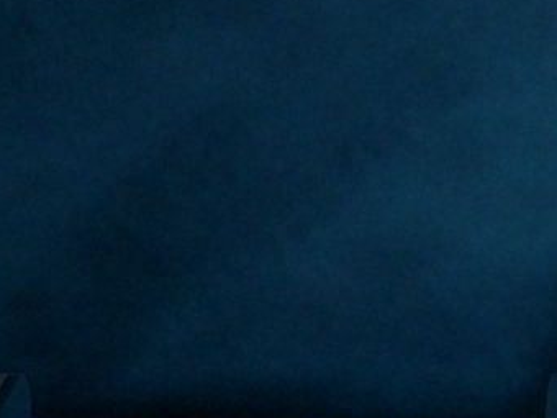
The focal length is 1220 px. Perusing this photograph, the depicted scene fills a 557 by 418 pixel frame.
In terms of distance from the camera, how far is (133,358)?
17.0cm

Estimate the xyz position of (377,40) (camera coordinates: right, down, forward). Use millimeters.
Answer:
(12, -20, 146)

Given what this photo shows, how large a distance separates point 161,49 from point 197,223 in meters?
0.024

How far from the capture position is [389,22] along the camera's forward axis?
145 mm

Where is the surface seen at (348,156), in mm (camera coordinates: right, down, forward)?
(9, -7, 154)

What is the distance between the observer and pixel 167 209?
0.158 m

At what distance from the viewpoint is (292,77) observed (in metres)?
0.149

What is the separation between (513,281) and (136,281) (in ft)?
0.166

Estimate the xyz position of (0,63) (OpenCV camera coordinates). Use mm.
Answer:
(-34, -18, 148)

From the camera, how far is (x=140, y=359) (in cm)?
17.0

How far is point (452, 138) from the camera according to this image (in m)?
0.153

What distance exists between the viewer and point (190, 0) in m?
0.144

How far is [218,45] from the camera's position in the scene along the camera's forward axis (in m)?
0.147

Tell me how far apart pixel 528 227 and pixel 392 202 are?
18 mm

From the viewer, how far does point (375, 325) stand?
6.57 inches
